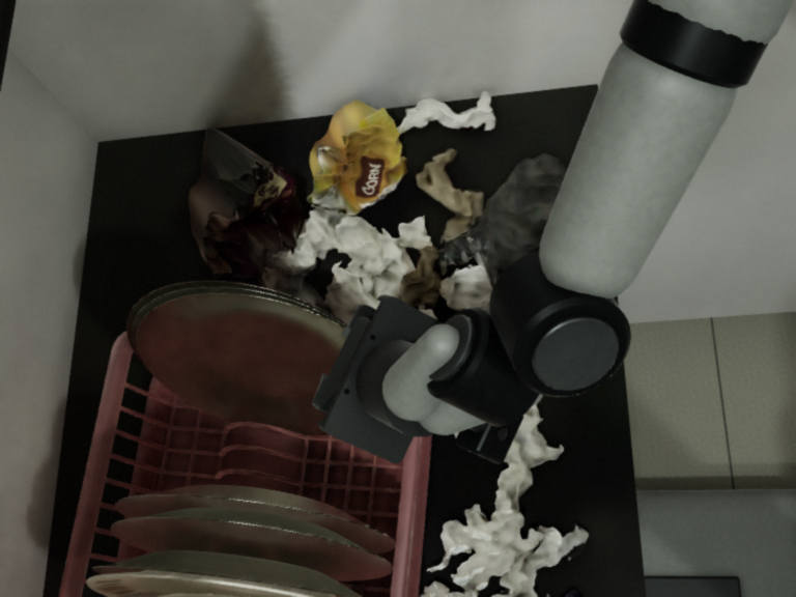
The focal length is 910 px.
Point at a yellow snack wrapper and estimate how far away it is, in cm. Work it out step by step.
Position in the image: (353, 170)
Opposite edges: (326, 210), (389, 115)
Size in pixels = √((389 − 326)² + (210 − 115)²) = 114 px
Real size ≈ 12.4 cm
Distance from the camera = focal length × real size ÷ size in pixels = 910 × 12.4 ÷ 114 = 99.0 cm
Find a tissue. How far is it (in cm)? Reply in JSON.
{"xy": [513, 478], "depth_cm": 86.3}
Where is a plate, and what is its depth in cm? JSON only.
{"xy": [264, 568], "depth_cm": 69.0}
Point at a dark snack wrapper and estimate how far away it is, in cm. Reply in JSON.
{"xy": [267, 196], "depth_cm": 95.6}
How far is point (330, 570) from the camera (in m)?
0.846
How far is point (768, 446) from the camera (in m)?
1.653
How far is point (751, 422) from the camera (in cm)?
167.3
